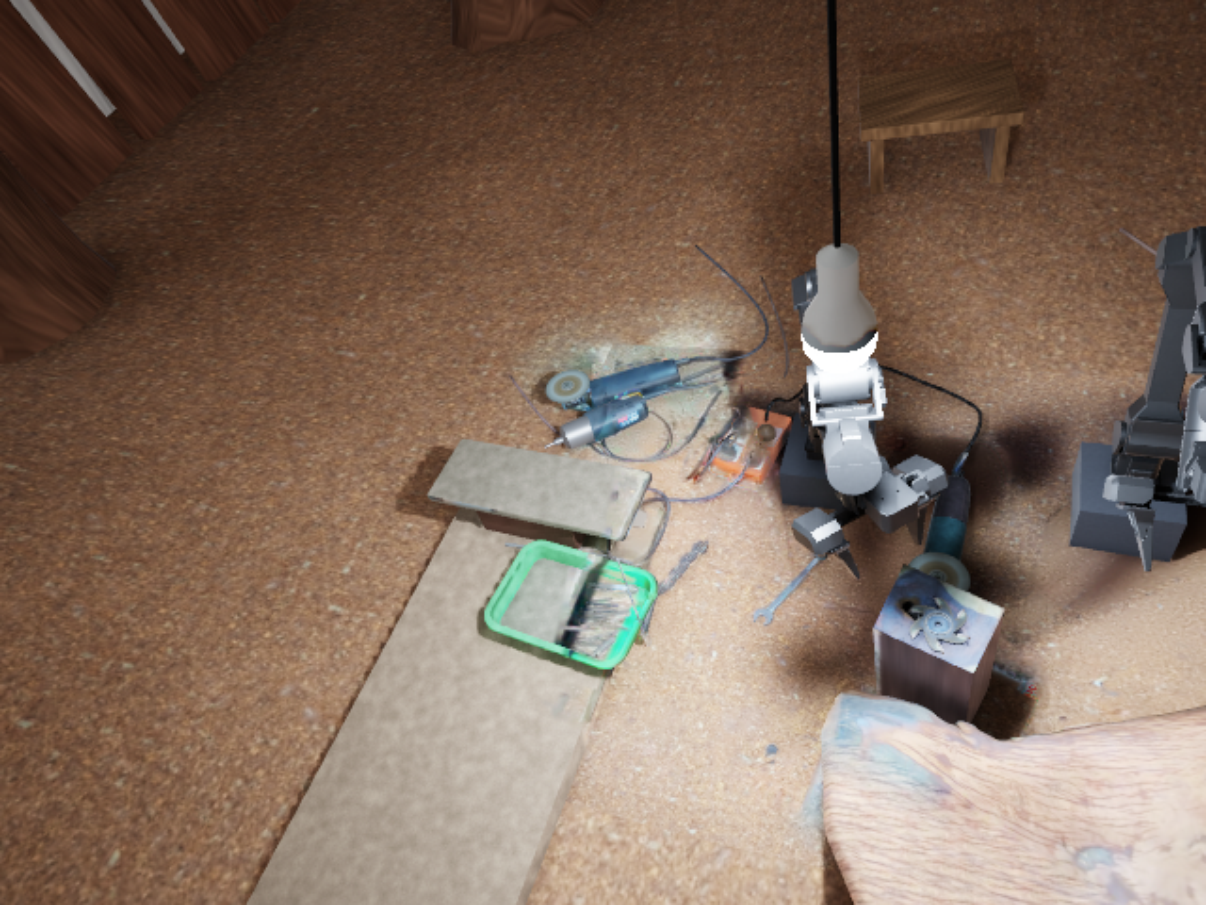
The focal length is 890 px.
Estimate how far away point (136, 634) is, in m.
1.730
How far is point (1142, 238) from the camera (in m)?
1.841
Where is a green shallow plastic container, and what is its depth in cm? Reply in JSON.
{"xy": [558, 579], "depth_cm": 156.1}
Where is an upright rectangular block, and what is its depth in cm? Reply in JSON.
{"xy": [967, 675], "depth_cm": 111.1}
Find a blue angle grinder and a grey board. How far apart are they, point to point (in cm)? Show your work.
Blue angle grinder: at (598, 393), depth ≈ 182.7 cm
Grey board: at (566, 481), depth ≈ 159.2 cm
Offset across the image ≈ 18.3 cm
Depth offset = 182.7 - 159.2 = 23.5 cm
Distance = sqrt(offset across the image^2 + depth offset^2) = sqrt(18.3^2 + 23.5^2) = 29.8 cm
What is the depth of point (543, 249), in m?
2.275
